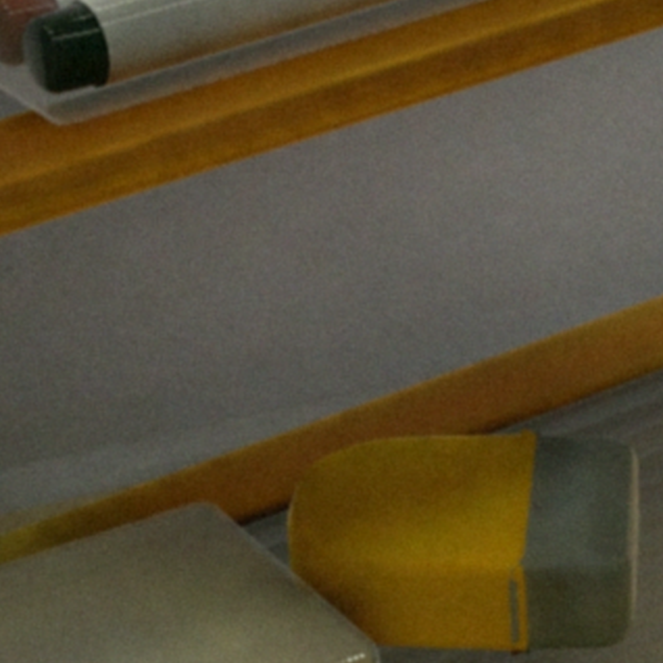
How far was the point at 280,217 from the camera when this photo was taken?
67.7 cm

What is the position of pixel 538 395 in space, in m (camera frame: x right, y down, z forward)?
(0.039, 0.012, 0.630)

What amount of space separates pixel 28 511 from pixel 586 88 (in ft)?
0.495

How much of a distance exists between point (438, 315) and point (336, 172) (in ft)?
0.141

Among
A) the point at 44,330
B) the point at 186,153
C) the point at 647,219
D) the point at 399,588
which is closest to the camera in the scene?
the point at 186,153

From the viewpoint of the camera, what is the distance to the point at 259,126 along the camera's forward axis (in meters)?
0.416

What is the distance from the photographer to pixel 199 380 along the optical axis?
0.684 m

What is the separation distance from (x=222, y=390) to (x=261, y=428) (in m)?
0.011

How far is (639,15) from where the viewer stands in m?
0.442

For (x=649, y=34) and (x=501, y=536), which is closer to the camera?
(x=501, y=536)

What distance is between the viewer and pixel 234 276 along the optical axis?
678 millimetres

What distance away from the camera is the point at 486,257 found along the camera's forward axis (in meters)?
0.701

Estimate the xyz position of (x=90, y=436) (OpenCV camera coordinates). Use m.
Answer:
(-0.048, 0.021, 0.679)

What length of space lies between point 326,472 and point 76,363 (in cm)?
11.5

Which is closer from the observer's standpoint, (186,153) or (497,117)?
(186,153)

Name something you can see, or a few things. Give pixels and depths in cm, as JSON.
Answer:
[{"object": "white flat box", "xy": [103, 649], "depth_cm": 54.0}]

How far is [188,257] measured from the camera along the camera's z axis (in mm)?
672

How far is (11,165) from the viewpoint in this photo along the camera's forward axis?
0.409m
